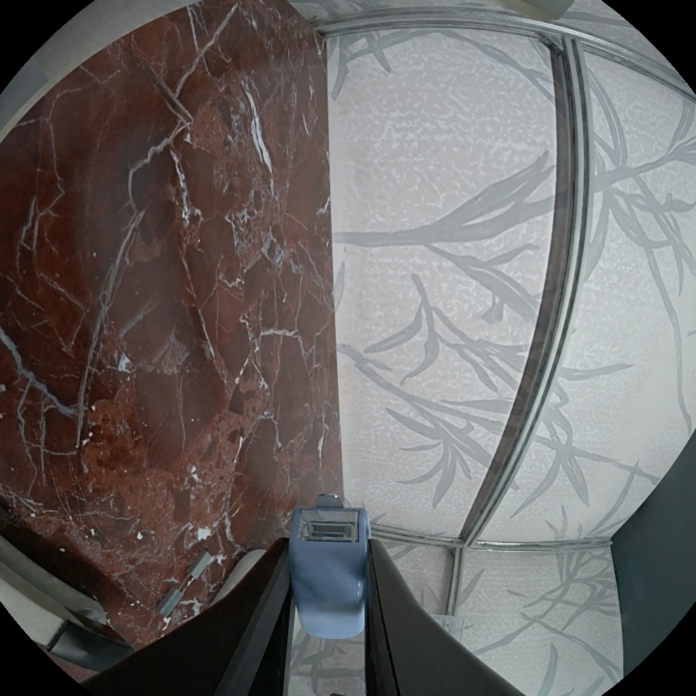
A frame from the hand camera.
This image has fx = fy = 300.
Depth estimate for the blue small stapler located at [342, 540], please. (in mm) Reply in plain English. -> Maybe 71 mm.
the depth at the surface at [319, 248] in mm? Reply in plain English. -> The depth is 393 mm.
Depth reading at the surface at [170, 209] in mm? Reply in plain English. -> That's 154 mm.
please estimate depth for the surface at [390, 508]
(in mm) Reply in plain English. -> Somewhere near 754 mm.
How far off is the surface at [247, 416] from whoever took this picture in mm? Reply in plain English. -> It's roughly 275 mm from the lens.
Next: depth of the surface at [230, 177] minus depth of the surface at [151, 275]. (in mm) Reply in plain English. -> That's about 49 mm.
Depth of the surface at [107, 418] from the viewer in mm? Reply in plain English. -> It's about 128 mm away.
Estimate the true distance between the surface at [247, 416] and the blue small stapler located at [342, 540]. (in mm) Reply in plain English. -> Best guess: 226 mm.
